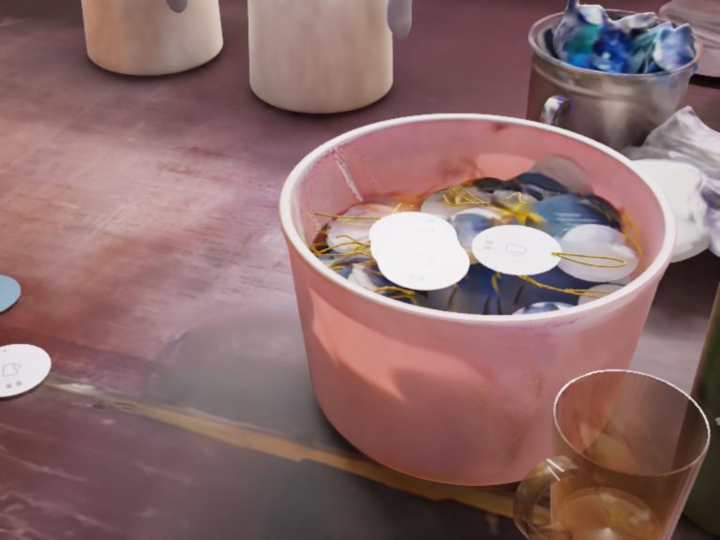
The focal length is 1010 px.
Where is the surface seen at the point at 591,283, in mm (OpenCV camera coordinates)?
(138, 8, 605)

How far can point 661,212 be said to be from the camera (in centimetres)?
57.5

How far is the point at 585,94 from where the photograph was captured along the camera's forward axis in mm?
830

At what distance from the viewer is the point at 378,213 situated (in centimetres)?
63.8

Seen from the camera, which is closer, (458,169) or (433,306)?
(433,306)

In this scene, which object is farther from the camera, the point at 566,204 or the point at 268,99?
the point at 268,99

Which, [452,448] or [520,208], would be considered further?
[520,208]

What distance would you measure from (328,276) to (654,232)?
0.659 ft

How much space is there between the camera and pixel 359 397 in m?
0.56

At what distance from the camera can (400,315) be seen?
497 mm

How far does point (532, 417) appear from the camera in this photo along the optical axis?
54.0cm

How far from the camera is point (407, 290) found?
56.0 centimetres

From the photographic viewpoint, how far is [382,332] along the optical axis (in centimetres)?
51.6

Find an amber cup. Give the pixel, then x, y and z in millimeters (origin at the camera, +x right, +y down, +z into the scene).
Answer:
(646,449), at (156, 98, 551)

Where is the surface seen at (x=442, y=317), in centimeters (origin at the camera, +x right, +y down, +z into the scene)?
(4.0, 2.3, 49.0)

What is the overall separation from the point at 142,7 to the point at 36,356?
0.45 meters

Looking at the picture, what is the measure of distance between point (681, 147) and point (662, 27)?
0.13 meters

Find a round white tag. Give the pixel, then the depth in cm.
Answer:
[421, 226], 60.4 cm

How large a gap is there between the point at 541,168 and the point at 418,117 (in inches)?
3.46
